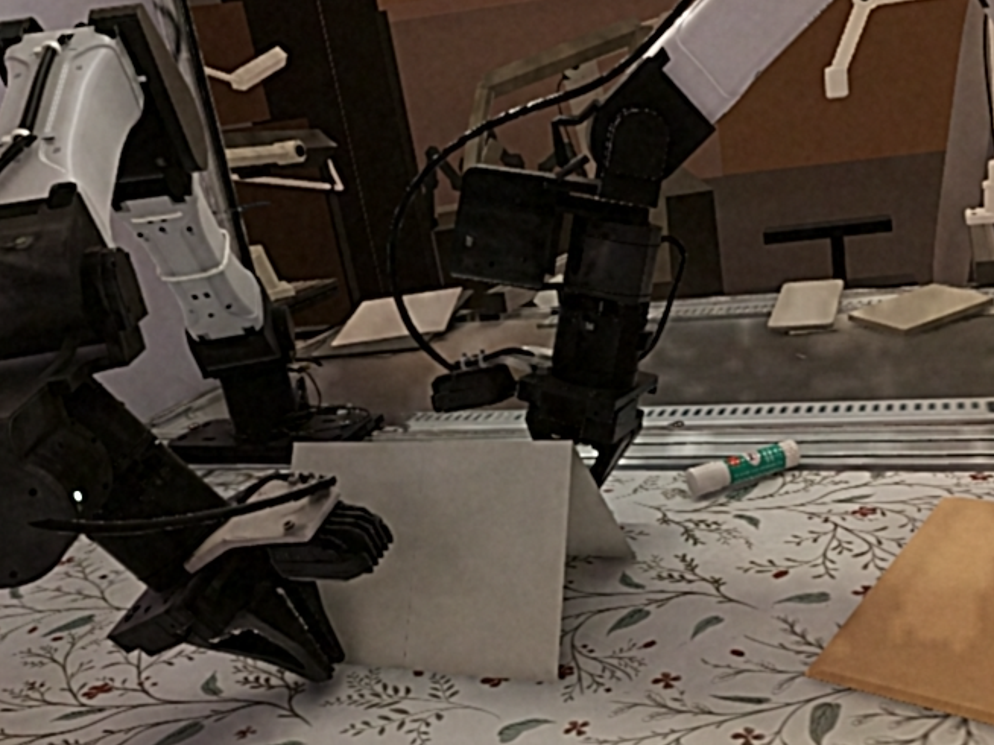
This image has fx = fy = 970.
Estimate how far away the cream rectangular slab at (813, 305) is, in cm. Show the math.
Actual size ≈ 7.3 cm
Endpoints: (775, 307), (838, 304)
Size in pixels = √((838 - 775)² + (307 - 304)²) = 63 px
Distance = focal length · actual size / size in pixels = 970 · 7.3 / 63 = 112.4 cm
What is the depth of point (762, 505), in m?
0.679
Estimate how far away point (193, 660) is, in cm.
58.8
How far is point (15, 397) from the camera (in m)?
0.406
